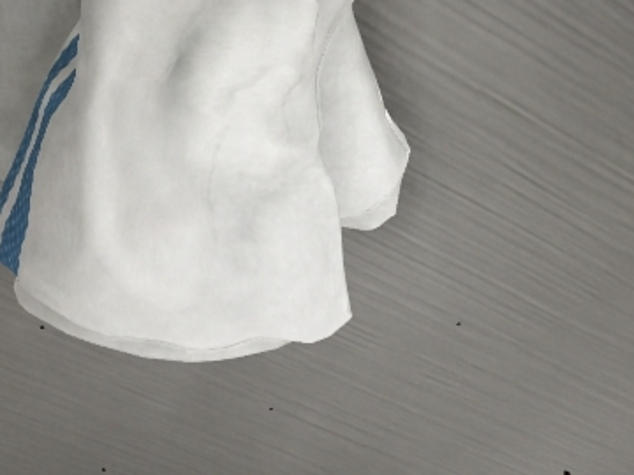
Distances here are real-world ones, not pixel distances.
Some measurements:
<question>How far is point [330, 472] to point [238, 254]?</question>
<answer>approximately 8.1 inches</answer>
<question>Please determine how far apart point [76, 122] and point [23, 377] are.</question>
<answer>approximately 7.6 inches</answer>
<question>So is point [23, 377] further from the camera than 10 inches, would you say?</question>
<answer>yep</answer>
